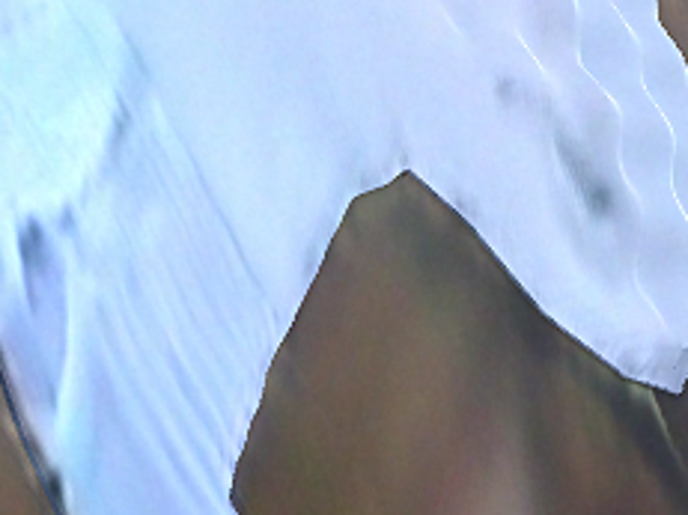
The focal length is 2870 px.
The distance separating the surface at <28, 251> and the white cloth strip @ <320, 43> is roughly 51cm.
Of the white cloth strip @ <320, 43> and the surface at <168, 138>, nearest the camera position is the surface at <168, 138>.
Between the surface at <183, 61> and the surface at <64, 311>, the one that comes first in depth is the surface at <64, 311>.
The distance from the camera to the surface at <28, 251> is 119cm.
The segment joining the surface at <278, 415> and the surface at <13, 305> has a length of 24cm.
The surface at <183, 61> lies at a distance from the surface at <168, 138> of about 8cm.
